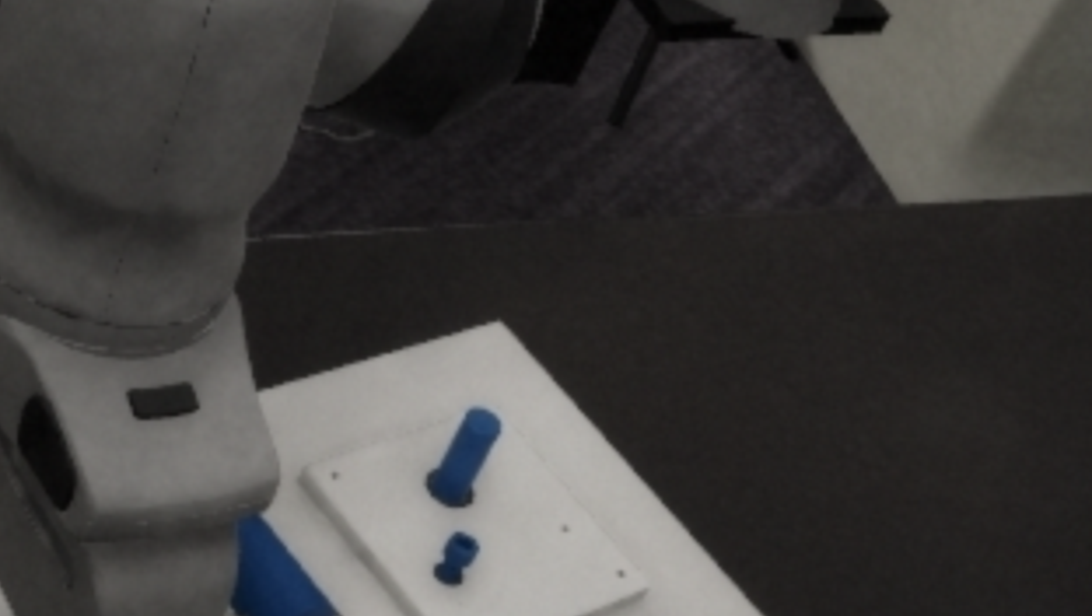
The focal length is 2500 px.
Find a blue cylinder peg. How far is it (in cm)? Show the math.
Location: (456, 484)
Endpoints: (444, 499), (489, 409)
Apparent size = sqrt((489 - 444)^2 + (499 - 409)^2) = 101 px
Actual size ≈ 4.4 cm
Distance from the camera = focal length * actual size / apparent size = 2500 * 4.4 / 101 = 108.9 cm
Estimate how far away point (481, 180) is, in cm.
253.2
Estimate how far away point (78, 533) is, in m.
0.699
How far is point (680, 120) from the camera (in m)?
2.743
